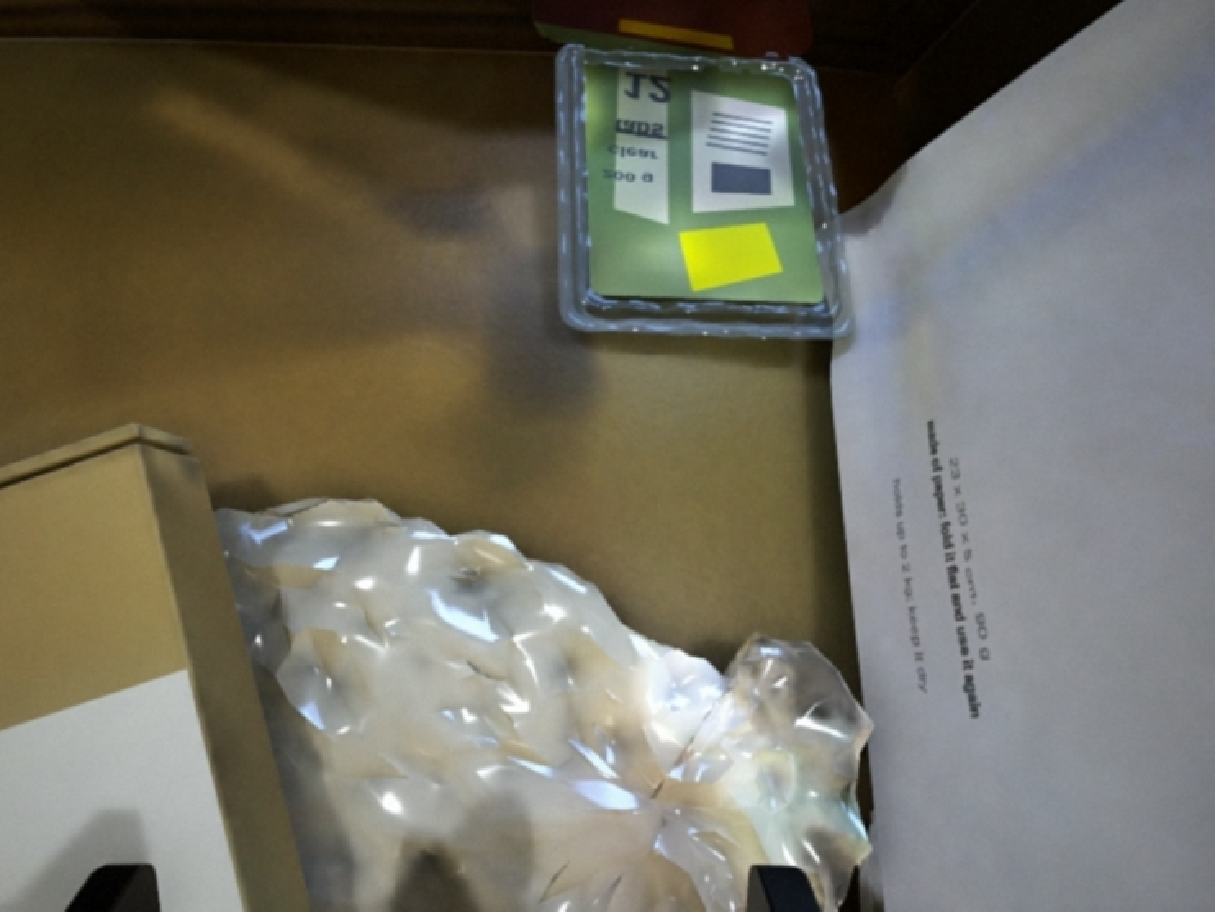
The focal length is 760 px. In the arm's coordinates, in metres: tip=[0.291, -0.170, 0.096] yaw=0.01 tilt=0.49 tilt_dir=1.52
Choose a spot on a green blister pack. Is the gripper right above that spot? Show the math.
Green blister pack: at (650, 202)
Going straight down, the gripper lands at: (476, 785)
Gap right in the picture ≈ 0.049 m
Gap up in the picture ≈ 0.161 m
Picture right, in the arm's axes = (cos(yaw), sin(yaw)) = (cos(0.01), sin(0.01)) = (1.000, 0.010)
Picture up, in the arm's axes = (-sin(yaw), cos(yaw)) = (-0.010, 1.000)
Move = gap right × picture right + gap up × picture up = 0.049 × (1.000, 0.010) + 0.161 × (-0.010, 1.000) = (0.047, 0.161) m
New position = tip + move = (0.291, -0.170) + (0.047, 0.161) = (0.338, -0.009) m
Distance to move = √(0.047² + 0.161²) = 0.168 m
Lined up (within 0.02 m)? 0.168 ≥ 0.02, so no
